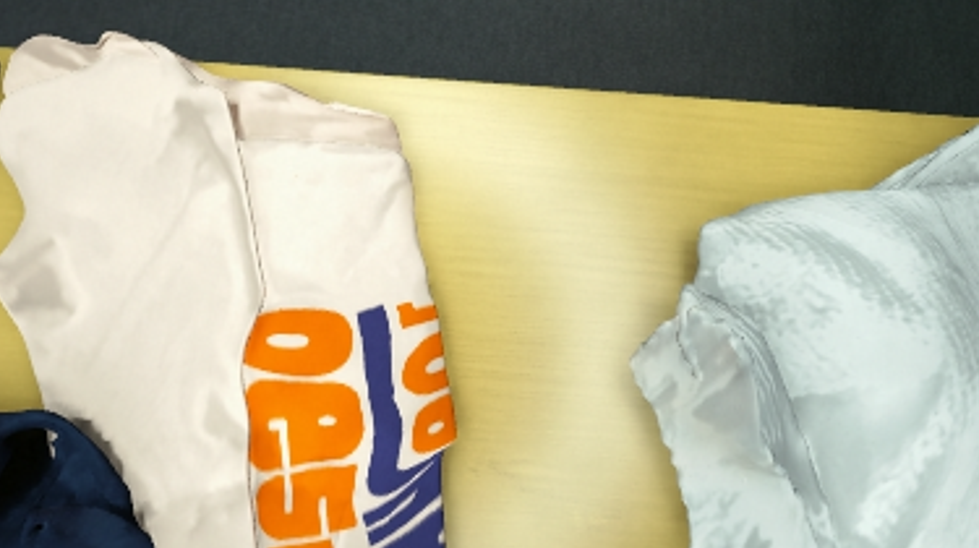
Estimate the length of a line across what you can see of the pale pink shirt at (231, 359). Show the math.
True size ≈ 19.9 cm
Edges: (41, 395), (438, 320)
Size in pixels = sqrt((438 - 41)^2 + (395 - 320)^2) = 404 px
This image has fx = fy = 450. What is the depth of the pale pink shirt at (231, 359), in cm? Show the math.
Distance = focal length * true size / size in pixels = 450 * 19.9 / 404 = 22.2 cm
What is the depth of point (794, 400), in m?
0.20
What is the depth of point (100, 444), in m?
0.22
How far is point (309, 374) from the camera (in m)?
0.23
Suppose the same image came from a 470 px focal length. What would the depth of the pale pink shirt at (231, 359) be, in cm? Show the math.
Distance = focal length * true size / size in pixels = 470 * 19.9 / 404 = 23.2 cm
